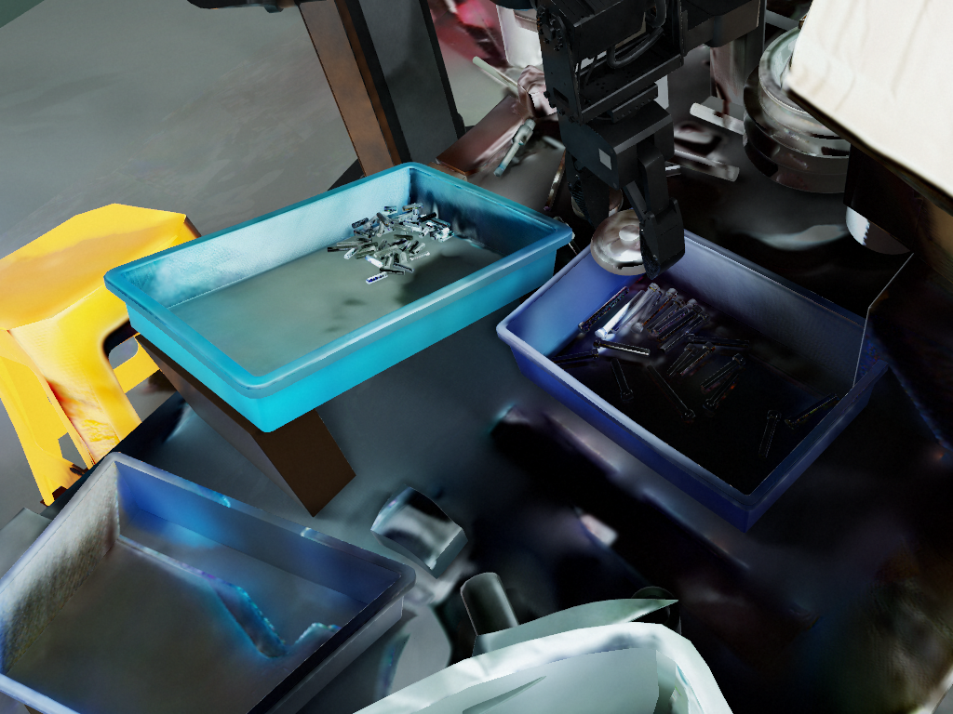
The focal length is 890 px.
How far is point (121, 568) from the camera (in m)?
0.781
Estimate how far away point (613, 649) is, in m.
0.553
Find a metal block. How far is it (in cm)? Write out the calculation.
Position in the image: (418, 514)
Edges: (382, 506), (456, 555)
Size in the image = sqrt((456 - 382)^2 + (555 - 506)^2) = 89 px
Actual size ≈ 7.7 cm
Distance from the camera = focal length * actual size / size in the image = 890 * 7.7 / 89 = 77.0 cm
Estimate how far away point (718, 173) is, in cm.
97.2
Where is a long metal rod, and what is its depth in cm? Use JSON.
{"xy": [729, 170], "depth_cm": 96.5}
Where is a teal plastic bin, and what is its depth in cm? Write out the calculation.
Position in the image: (238, 314)
Edges: (170, 357), (553, 218)
Size in the image = sqrt((553 - 170)^2 + (357 - 218)^2) = 407 px
Actual size ≈ 38.3 cm
Distance from the camera = focal length * actual size / size in the image = 890 * 38.3 / 407 = 83.8 cm
